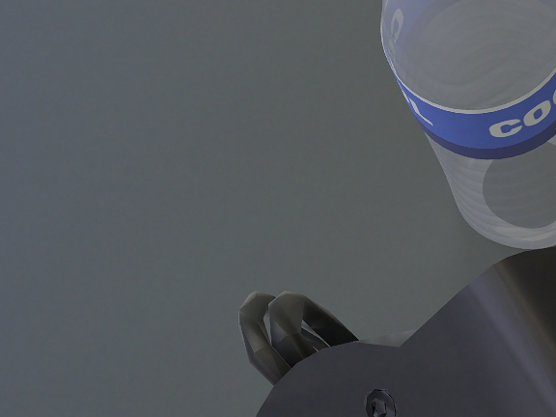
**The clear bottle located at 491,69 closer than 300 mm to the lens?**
no

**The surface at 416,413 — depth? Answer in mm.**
258 mm

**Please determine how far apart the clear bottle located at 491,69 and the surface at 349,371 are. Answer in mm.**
304 mm

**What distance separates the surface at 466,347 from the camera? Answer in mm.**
251 mm

